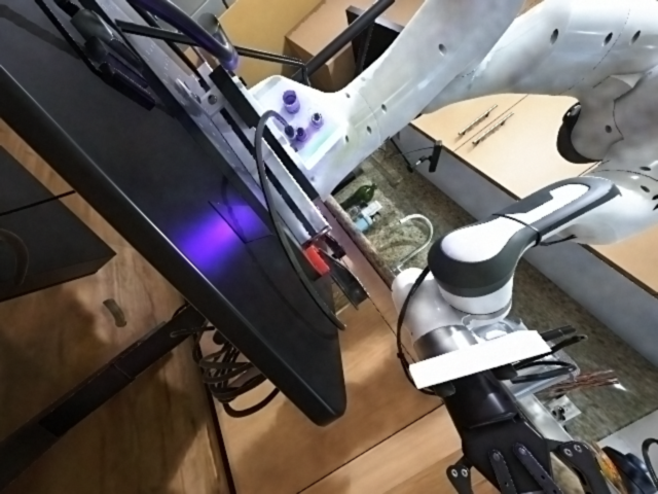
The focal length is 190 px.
which is nearer, the cord seen at (257, 149) or point (427, 219)
the cord seen at (257, 149)

which is nearer, point (573, 120) or point (188, 288)
point (188, 288)

which is nearer, point (351, 432) or point (622, 93)
point (622, 93)

which is nearer, point (522, 444) or point (154, 4)
point (154, 4)

Quick check: how far is point (351, 432) from the cord seen at (257, 149)?
67.7 centimetres

